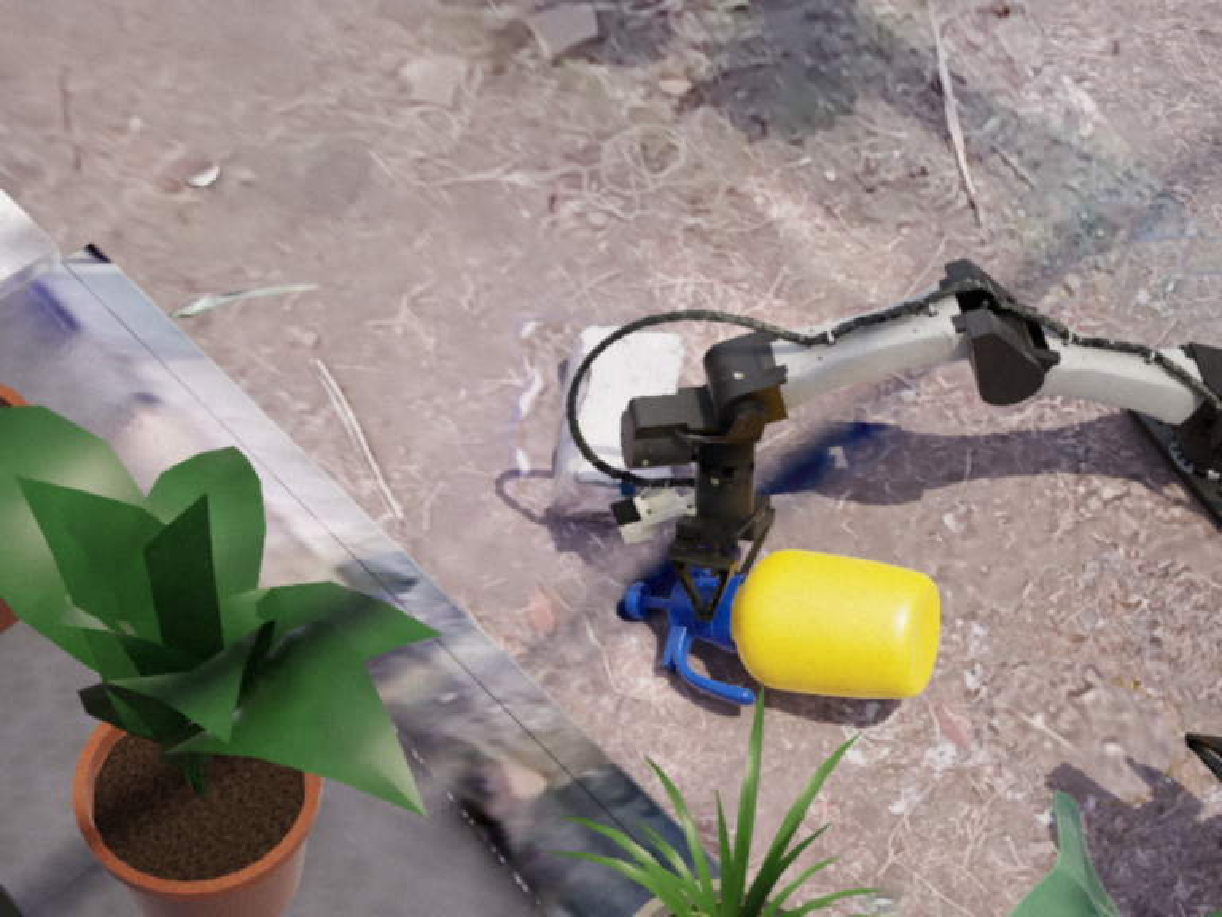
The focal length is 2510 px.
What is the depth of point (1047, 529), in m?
2.56
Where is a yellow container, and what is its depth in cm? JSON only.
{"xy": [807, 602], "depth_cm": 237.1}
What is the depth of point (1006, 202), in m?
2.82
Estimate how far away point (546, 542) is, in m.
2.58
